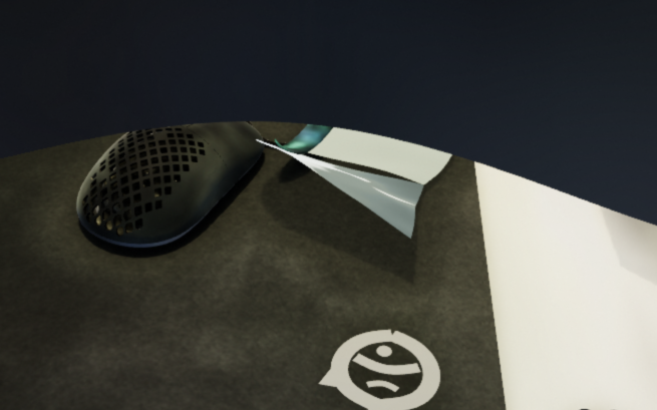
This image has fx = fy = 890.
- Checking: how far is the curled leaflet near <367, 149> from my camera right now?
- Approx. 513 millimeters.
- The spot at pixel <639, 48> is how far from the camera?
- Approx. 250 millimeters.
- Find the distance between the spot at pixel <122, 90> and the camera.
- Approx. 296 millimeters.
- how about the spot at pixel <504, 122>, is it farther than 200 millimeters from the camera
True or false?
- True.
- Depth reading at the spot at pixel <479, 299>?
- Approx. 432 millimeters.
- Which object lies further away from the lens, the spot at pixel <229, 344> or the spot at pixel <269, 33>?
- The spot at pixel <229, 344>.
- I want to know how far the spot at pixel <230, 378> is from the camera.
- Approx. 388 millimeters.
